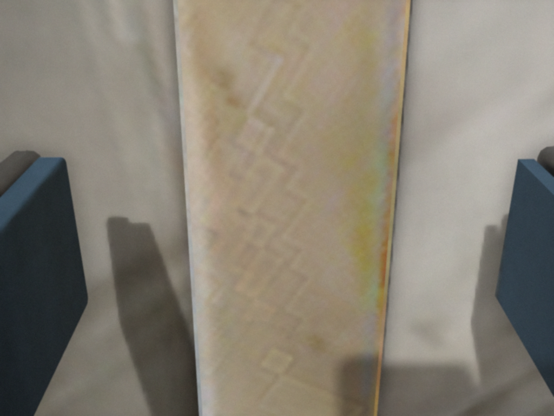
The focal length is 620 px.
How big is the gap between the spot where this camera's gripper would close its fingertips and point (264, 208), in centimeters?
1.0

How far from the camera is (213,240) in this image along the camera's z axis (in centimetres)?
9.2

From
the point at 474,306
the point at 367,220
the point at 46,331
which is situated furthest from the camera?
the point at 474,306

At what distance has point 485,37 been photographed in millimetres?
92

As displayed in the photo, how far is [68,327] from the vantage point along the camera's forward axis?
77mm

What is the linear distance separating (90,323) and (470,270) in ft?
0.226

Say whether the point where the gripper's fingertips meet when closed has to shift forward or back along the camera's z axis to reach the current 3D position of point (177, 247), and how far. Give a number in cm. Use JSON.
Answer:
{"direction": "forward", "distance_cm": 2.5}

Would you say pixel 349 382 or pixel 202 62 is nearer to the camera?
pixel 202 62

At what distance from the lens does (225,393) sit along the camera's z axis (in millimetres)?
105

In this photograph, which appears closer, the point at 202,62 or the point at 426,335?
the point at 202,62

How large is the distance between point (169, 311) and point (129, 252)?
0.54 inches

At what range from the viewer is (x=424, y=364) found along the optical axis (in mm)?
117

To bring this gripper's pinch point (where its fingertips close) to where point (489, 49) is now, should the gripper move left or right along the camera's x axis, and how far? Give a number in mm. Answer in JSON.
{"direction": "right", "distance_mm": 30}

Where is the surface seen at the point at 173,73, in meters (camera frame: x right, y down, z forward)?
(-0.016, -0.020, 0.094)

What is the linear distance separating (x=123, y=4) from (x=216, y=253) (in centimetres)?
3.9

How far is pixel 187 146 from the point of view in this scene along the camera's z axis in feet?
0.283

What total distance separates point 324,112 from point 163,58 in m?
0.027

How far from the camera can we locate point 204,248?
0.305ft

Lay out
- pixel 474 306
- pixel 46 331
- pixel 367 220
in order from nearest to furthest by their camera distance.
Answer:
1. pixel 46 331
2. pixel 367 220
3. pixel 474 306

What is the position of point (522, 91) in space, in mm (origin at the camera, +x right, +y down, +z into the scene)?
(38, -18, 95)

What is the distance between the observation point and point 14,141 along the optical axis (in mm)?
98

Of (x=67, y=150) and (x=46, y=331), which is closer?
(x=46, y=331)

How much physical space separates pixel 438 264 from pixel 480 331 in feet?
0.056

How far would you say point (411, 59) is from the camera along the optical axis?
9.3 centimetres

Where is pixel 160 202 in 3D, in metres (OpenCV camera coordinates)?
(-0.019, -0.001, 0.103)

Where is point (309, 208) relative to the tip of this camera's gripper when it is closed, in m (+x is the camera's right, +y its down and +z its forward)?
(0.003, -0.003, 0.009)
